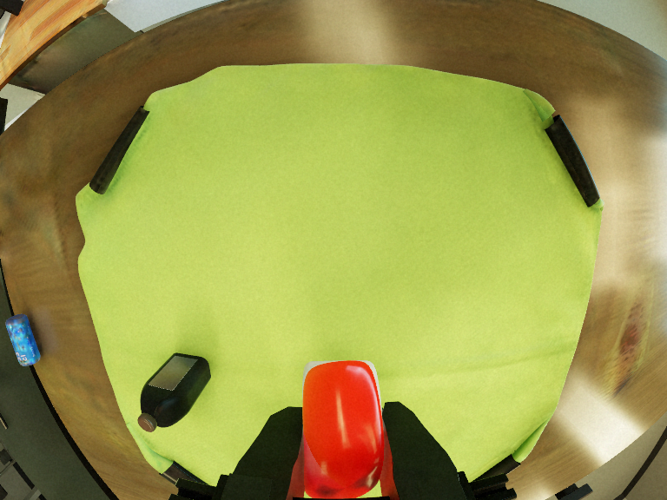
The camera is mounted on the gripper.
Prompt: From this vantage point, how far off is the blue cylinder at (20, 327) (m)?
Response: I'd estimate 0.115 meters.

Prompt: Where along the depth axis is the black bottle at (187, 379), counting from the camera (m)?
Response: Roughly 0.107 meters.

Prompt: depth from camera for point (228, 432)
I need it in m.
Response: Estimated at 0.137 meters.

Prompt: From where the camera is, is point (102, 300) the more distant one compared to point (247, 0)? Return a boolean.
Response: True

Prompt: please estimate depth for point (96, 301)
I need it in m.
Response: That's 0.123 meters.

